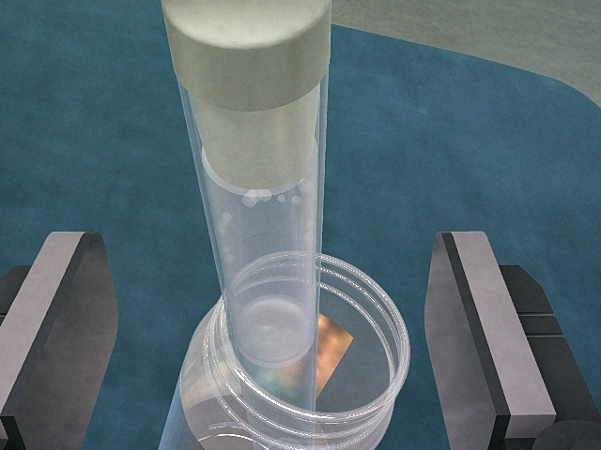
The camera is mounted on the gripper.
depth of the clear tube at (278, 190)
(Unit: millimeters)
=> Around 99 mm.
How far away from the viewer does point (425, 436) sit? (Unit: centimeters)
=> About 29.1 cm from the camera.
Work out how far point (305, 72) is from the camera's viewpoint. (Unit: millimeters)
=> That's 83 mm.
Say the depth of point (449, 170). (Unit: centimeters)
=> 41.5 cm.
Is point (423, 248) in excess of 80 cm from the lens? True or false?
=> false
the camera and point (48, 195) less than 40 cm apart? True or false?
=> true
